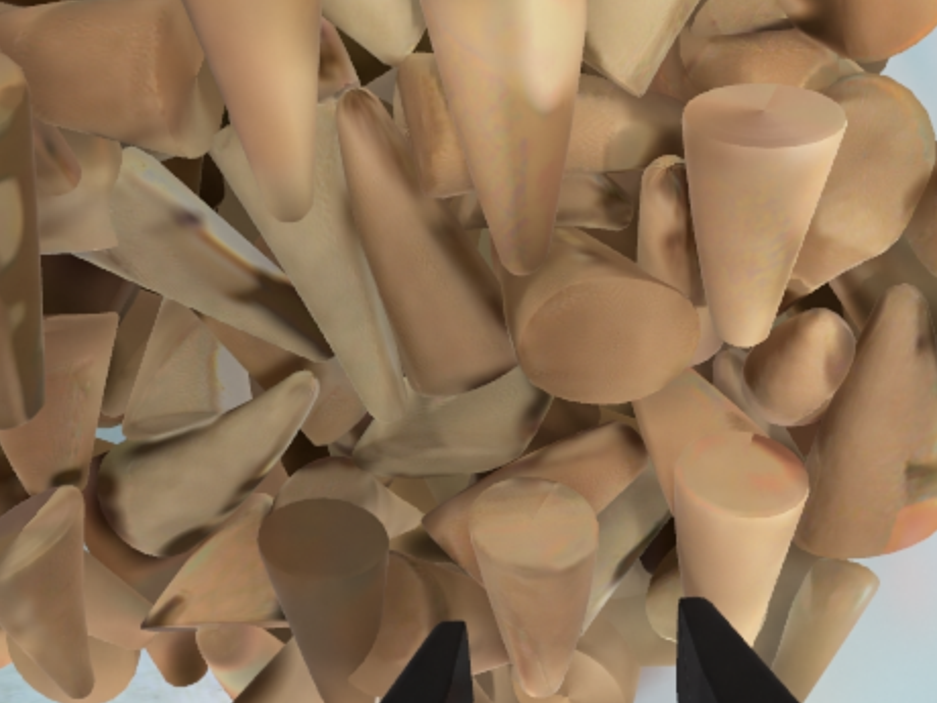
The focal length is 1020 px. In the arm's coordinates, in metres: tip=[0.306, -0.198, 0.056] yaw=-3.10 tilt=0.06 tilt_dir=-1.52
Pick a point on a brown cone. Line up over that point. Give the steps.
Brown cone: pixel (341, 587)
Where the gripper would land: (567, 517)
Error right in the image ≈ -0.029 m
Error up in the image ≈ -0.004 m
Image right, in the arm's axes = (cos(yaw), sin(yaw)) = (cos(-3.10), sin(-3.10)) = (-0.999, -0.042)
Image up, in the arm's axes = (-sin(yaw), cos(yaw)) = (0.042, -0.999)
Move = error right × image right + error up × image up = -0.029 × (-0.999, -0.042) + (-0.004) × (0.042, -0.999) = (0.029, 0.005) m
Goal = tip + move = (0.306, -0.198) + (0.029, 0.005) = (0.335, -0.193) m
Distance to move = √(0.029² + 0.005²) = 0.029 m
Lined up to begin with (within 0.02 m)? 0.029 ≥ 0.02, so no
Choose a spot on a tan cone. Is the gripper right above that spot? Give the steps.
Tan cone: pixel (762, 166)
Where the gripper would land: (567, 517)
Error right in the image ≈ 0.022 m
Error up in the image ≈ 0.050 m
Image right, in the arm's axes = (cos(yaw), sin(yaw)) = (cos(-3.10), sin(-3.10)) = (-0.999, -0.042)
Image up, in the arm's axes = (-sin(yaw), cos(yaw)) = (0.042, -0.999)
Move = error right × image right + error up × image up = 0.022 × (-0.999, -0.042) + 0.050 × (0.042, -0.999) = (-0.020, -0.051) m
Goal = tip + move = (0.306, -0.198) + (-0.020, -0.051) = (0.286, -0.249) m
Distance to move = √((-0.020)² + (-0.051)²) = 0.055 m
Lined up (within 0.02 m)? 0.055 ≥ 0.02, so no
